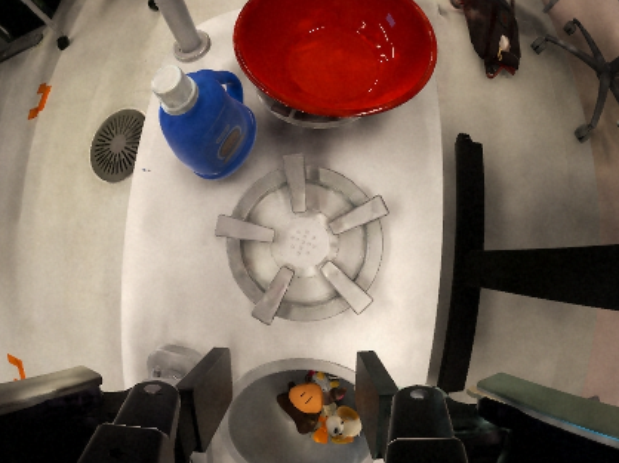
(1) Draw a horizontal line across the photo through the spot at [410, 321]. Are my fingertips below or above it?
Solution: below
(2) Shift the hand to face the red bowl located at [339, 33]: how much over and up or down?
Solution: right 35 mm, up 248 mm
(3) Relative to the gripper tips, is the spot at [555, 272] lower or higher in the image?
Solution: higher
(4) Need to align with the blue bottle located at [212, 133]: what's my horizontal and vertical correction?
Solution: left 58 mm, up 120 mm
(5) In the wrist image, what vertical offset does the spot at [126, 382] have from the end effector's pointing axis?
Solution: down 100 mm
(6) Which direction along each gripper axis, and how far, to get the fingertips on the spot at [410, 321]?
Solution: right 96 mm, down 20 mm, forward 149 mm
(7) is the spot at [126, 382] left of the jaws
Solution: yes
